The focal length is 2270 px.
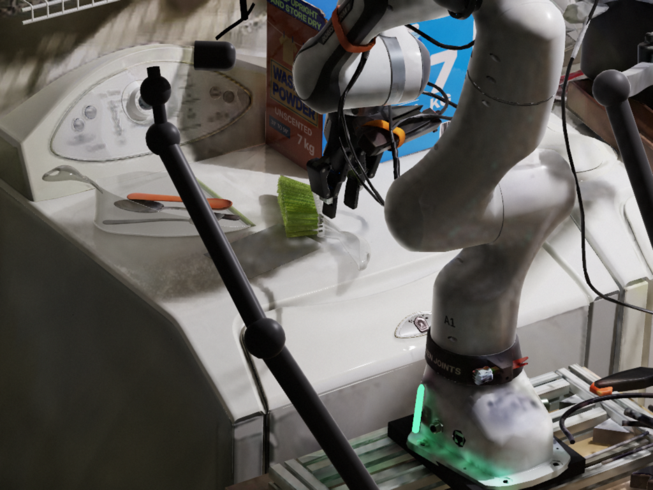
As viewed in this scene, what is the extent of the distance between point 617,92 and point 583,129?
85.6cm

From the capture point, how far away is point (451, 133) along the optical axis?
2.754 metres

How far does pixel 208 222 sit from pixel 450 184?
448mm

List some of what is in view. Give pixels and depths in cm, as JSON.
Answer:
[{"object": "green brush", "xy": [300, 217], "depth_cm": 329.1}]

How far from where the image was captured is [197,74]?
3.532 meters

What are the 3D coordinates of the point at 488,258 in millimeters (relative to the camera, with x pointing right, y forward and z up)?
(204, 2867, -16)

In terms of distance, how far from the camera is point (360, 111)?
3127mm

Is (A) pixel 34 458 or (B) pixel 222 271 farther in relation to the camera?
(A) pixel 34 458

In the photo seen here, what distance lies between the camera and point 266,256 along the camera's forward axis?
3245 mm

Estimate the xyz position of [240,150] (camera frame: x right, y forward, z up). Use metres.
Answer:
(-0.135, 3.568, 0.149)

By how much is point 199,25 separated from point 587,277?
43.99 inches

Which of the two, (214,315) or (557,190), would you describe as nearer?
(557,190)

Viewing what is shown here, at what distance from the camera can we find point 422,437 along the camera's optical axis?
295.0cm

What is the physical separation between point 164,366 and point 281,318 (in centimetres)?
17.5

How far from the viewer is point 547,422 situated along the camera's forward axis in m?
2.894

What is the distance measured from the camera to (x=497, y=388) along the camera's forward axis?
113.57 inches

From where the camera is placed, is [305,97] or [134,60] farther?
[134,60]

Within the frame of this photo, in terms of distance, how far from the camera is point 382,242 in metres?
3.299
